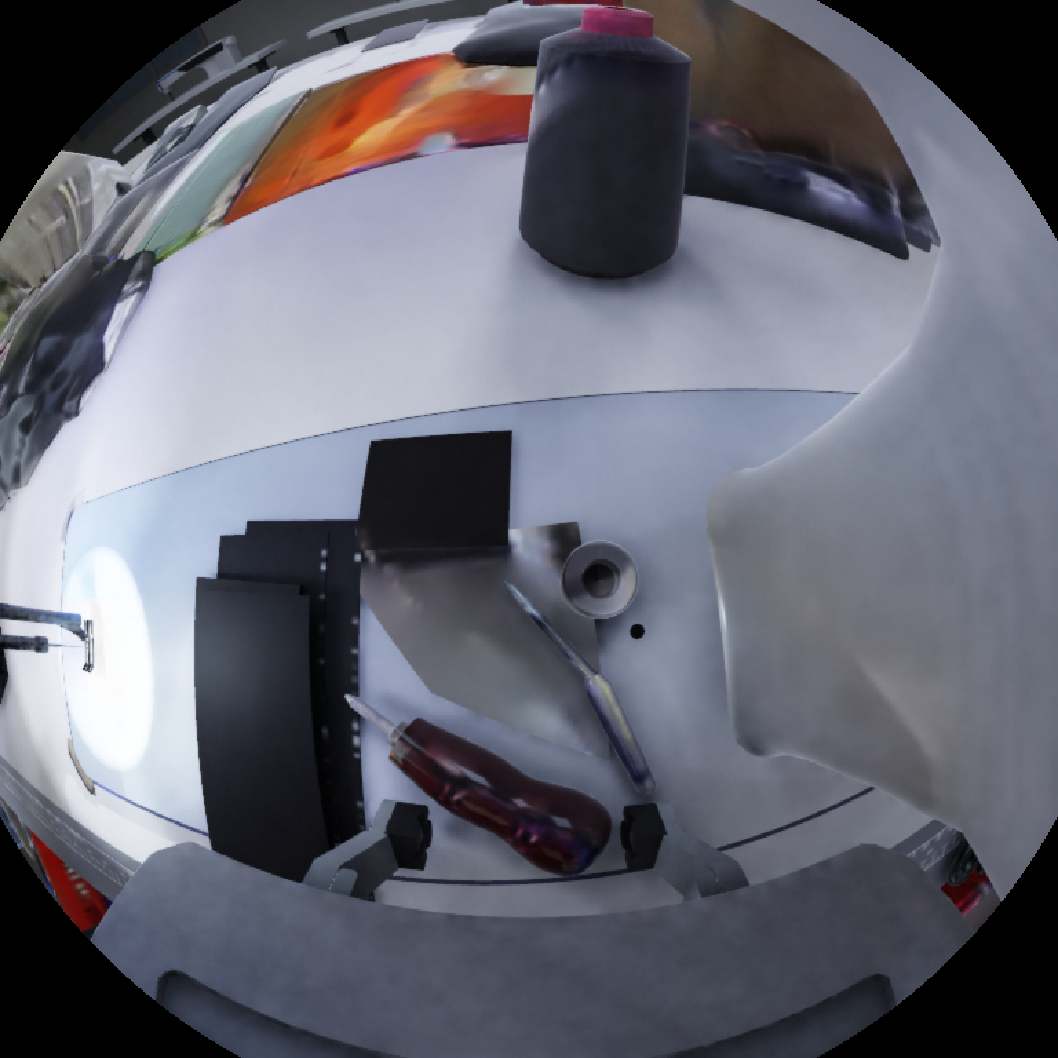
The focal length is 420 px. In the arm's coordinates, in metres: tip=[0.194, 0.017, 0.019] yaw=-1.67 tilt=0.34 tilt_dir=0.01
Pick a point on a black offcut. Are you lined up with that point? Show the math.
Black offcut: at (408, 493)
Going straight down, the gripper lands at: (526, 811)
Offset right in the picture: about -0.042 m
Offset up in the picture: about 0.112 m
Picture right, in the arm's axes = (cos(yaw), sin(yaw)) = (cos(-1.67), sin(-1.67)) = (-0.099, -0.995)
Picture up, in the arm's axes = (-sin(yaw), cos(yaw)) = (0.995, -0.099)
Move = offset right * picture right + offset up * picture up = -0.042 * (-0.099, -0.995) + 0.112 * (0.995, -0.099) = (0.116, 0.031) m
New position = tip + move = (0.194, 0.017) + (0.116, 0.031) = (0.310, 0.048) m
Distance to move = sqrt(0.116^2 + 0.031^2) = 0.120 m
Lined up (within 0.02 m)? 0.120 >= 0.02, so no
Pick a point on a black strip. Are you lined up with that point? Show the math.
Black strip: at (245, 710)
Going straight down, the gripper lands at: (526, 811)
Offset right in the picture: about -0.106 m
Offset up in the picture: about 0.028 m
Picture right, in the arm's axes = (cos(yaw), sin(yaw)) = (cos(-1.67), sin(-1.67)) = (-0.099, -0.995)
Picture up, in the arm's axes = (-sin(yaw), cos(yaw)) = (0.995, -0.099)
Move = offset right * picture right + offset up * picture up = -0.106 * (-0.099, -0.995) + 0.028 * (0.995, -0.099) = (0.038, 0.103) m
New position = tip + move = (0.194, 0.017) + (0.038, 0.103) = (0.232, 0.120) m
Distance to move = sqrt(0.038^2 + 0.103^2) = 0.110 m
Lined up (within 0.02 m)? 0.110 >= 0.02, so no
